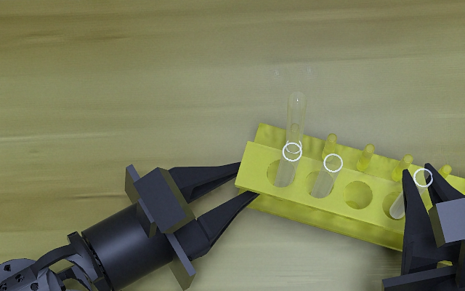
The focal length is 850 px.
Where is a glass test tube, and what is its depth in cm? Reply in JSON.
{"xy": [422, 184], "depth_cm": 62.3}
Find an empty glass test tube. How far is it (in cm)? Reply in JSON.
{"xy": [329, 162], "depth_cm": 66.0}
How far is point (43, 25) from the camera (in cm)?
82.8
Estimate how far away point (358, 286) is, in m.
0.753
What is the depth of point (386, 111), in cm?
79.1
